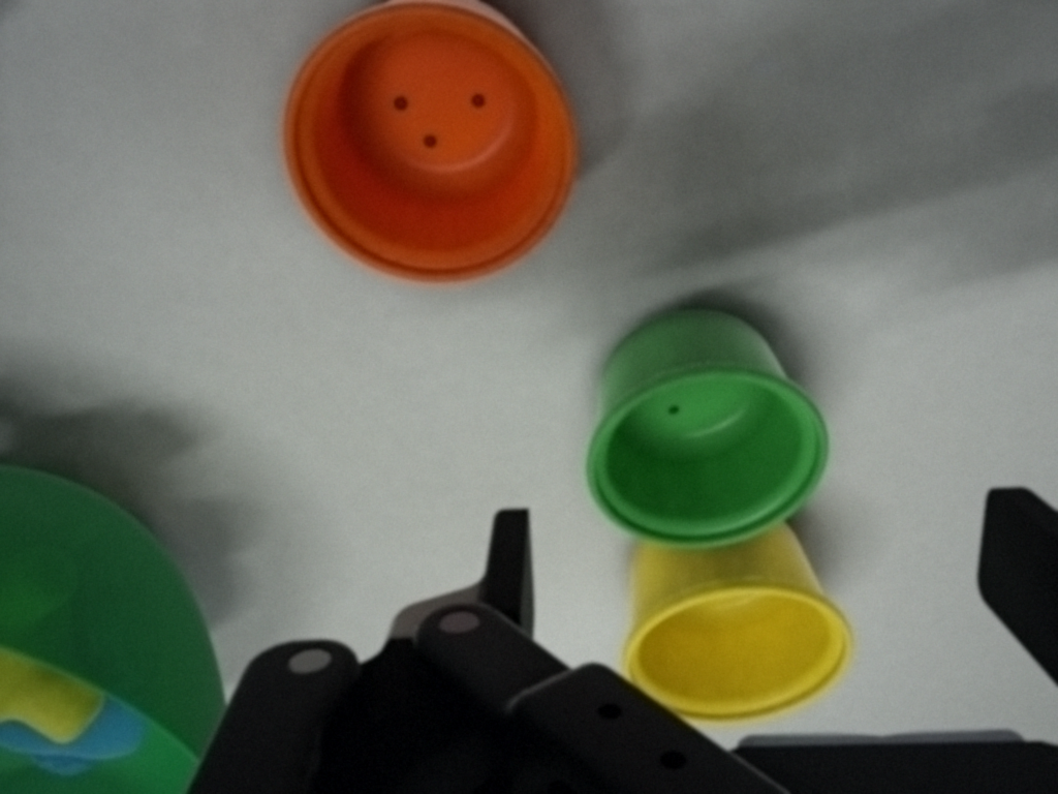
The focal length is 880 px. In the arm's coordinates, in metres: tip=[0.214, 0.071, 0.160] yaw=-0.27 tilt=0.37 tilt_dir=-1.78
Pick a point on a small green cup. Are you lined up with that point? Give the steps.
Small green cup: at (682, 402)
Going straight down, the gripper lands at: (689, 328)
Error right in the picture ≈ 0.000 m
Error up in the picture ≈ -0.026 m
Picture right, in the arm's axes = (cos(yaw), sin(yaw)) = (cos(-0.27), sin(-0.27)) = (0.964, -0.267)
Picture up, in the arm's axes = (-sin(yaw), cos(yaw)) = (0.267, 0.964)
Move = error right · picture right + error up · picture up = 0.000 · (0.964, -0.267) + (-0.026) · (0.267, 0.964) = (-0.007, -0.025) m
Goal = tip + move = (0.214, 0.071) + (-0.007, -0.025) = (0.207, 0.046) m
Distance to move = √((-0.007)² + (-0.025)²) = 0.026 m
Lined up (within 0.02 m)? 0.026 ≥ 0.02, so no
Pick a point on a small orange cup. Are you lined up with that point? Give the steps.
Small orange cup: at (475, 139)
Going straight down, the gripper lands at: (689, 328)
Error right in the picture ≈ -0.048 m
Error up in the picture ≈ 0.051 m
Picture right, in the arm's axes = (cos(yaw), sin(yaw)) = (cos(-0.27), sin(-0.27)) = (0.964, -0.267)
Picture up, in the arm's axes = (-sin(yaw), cos(yaw)) = (0.267, 0.964)
Move = error right · picture right + error up · picture up = -0.048 · (0.964, -0.267) + 0.051 · (0.267, 0.964) = (-0.033, 0.062) m
Goal = tip + move = (0.214, 0.071) + (-0.033, 0.062) = (0.181, 0.133) m
Distance to move = √((-0.033)² + 0.062²) = 0.070 m
Lined up (within 0.02 m)? 0.070 ≥ 0.02, so no
